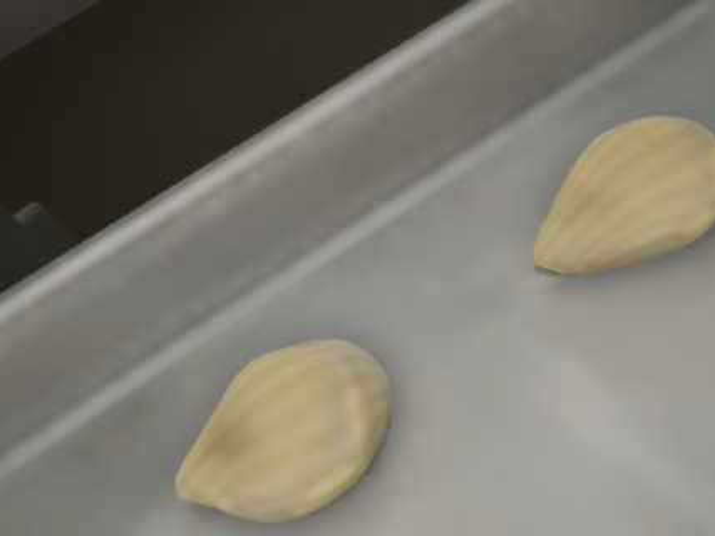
From the viewpoint of this photo, point (258, 339) is 14.4 cm away.
Point (494, 325) is at a depth of 12.8 cm.
Weighing point (292, 389) against point (313, 193) for camera distance, the nearer is point (292, 389).
The distance between the lens and the dough mound at (675, 161) is 12.0 cm.
In this photo, of point (672, 372) and point (148, 283), the more distant one is point (148, 283).
